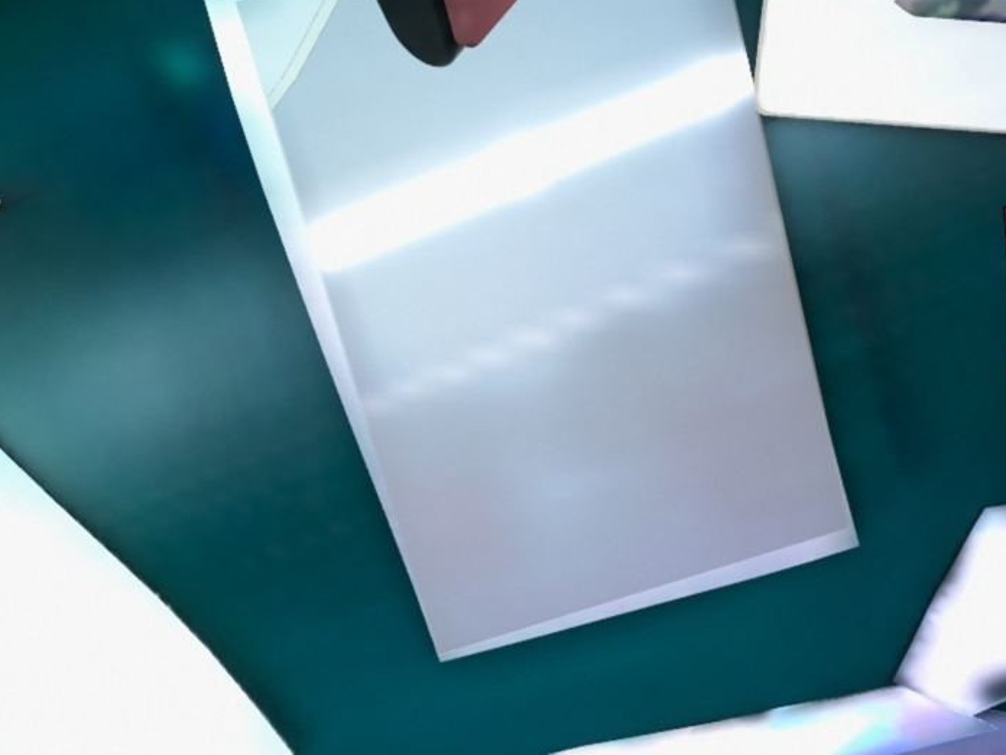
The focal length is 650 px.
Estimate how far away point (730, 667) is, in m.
0.258
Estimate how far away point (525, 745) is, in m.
0.261
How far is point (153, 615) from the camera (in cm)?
25.5
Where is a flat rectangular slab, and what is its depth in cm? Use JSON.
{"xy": [581, 449], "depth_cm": 23.0}
